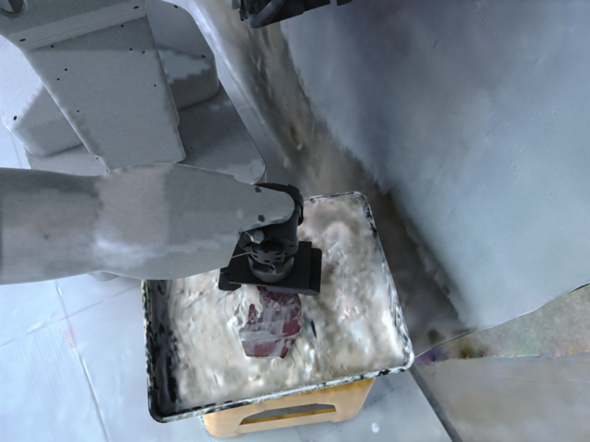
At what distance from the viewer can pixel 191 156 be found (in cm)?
103.4

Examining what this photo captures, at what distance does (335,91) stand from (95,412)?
894 millimetres

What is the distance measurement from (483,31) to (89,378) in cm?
107.3

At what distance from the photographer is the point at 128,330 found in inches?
42.81

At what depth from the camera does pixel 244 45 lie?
1.19m

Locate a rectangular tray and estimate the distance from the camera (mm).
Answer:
[147,312], 607 mm

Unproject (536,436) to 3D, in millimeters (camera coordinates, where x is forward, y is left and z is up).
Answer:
(1109, -619, -554)

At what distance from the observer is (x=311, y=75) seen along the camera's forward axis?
865 mm

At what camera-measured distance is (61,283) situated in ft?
3.70

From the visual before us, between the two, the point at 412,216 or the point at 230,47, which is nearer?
the point at 412,216

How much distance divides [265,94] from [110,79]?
1.786 feet

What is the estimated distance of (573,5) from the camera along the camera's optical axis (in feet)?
1.11

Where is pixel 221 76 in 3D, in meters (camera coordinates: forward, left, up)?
(1.447, 0.246, 0.485)

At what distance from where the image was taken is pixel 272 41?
986mm

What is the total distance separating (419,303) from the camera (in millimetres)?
826

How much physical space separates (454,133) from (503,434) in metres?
0.93

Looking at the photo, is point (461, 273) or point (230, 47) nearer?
point (461, 273)
